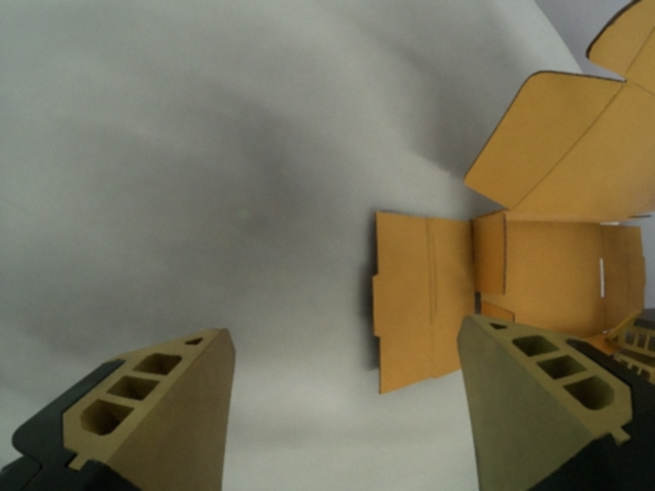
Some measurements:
<question>Tell me if point (11,262) is nearer to the camera than 5.2 centimetres.</question>
<answer>No.</answer>
<question>Under 5.6 centimetres from the camera, point (14,175)?</question>
<answer>No.</answer>
<question>Which of point (627,136) and point (172,481) is at the front, depth-wise?</question>
<answer>point (172,481)</answer>
<question>What's the distance to point (300,361) from the camera position, in centimetres? Leave out the unit.</question>
<answer>14.3</answer>
